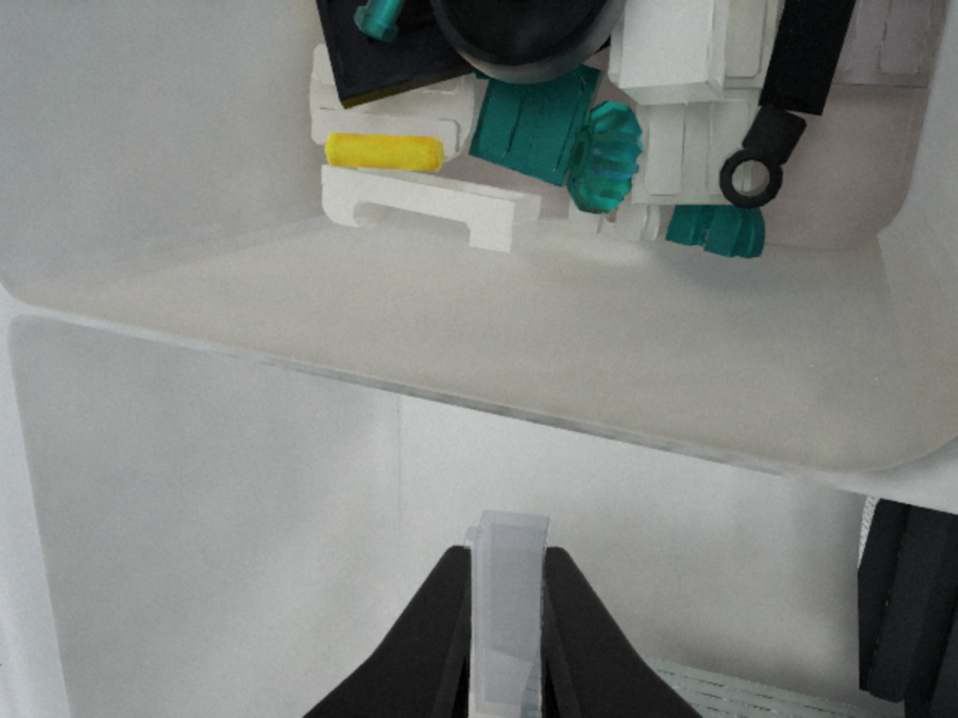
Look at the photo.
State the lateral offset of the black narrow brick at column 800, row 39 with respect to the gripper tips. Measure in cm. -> 3.4 cm right, roughly.
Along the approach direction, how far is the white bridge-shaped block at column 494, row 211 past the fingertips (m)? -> Something like 0.019 m.
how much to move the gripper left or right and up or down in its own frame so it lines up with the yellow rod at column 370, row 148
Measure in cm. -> It's 2.0 cm left and 5.7 cm up in the gripper's frame.
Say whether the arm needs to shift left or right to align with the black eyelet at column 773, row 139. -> Easy: right.
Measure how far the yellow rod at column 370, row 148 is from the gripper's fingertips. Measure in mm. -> The gap is 64 mm.
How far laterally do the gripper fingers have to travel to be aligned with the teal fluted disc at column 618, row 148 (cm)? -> My estimate is 1.4 cm right.
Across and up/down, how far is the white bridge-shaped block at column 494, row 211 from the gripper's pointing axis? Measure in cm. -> It's 0.3 cm left and 4.9 cm up.
